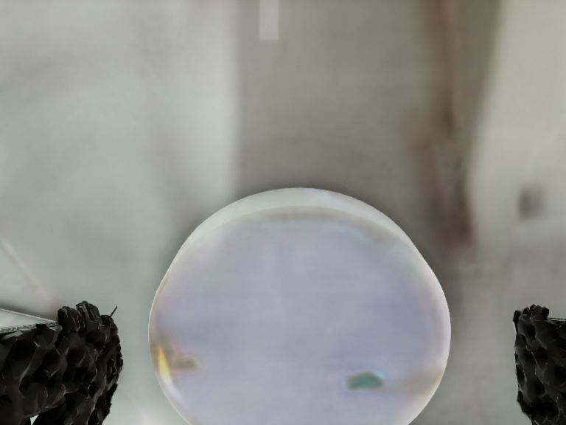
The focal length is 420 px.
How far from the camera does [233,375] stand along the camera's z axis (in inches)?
3.73

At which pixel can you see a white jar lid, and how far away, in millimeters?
[269,278], 86 millimeters

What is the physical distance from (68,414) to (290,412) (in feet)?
0.159

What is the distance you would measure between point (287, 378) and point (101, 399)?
0.039m

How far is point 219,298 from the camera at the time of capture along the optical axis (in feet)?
0.288

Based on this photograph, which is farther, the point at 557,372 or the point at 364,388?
the point at 364,388

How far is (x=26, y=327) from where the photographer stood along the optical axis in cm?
6.3

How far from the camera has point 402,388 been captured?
96 mm

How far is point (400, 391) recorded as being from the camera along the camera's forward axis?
0.315 feet

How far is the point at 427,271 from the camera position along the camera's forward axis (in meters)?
0.087

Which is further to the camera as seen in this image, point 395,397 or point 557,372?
point 395,397

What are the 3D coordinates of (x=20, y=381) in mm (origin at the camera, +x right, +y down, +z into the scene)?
(-36, 23, 58)

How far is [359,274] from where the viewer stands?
0.281ft

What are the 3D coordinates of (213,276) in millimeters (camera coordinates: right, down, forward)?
(-14, 13, 86)

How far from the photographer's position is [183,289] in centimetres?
8.7

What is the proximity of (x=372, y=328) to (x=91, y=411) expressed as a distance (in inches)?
2.27
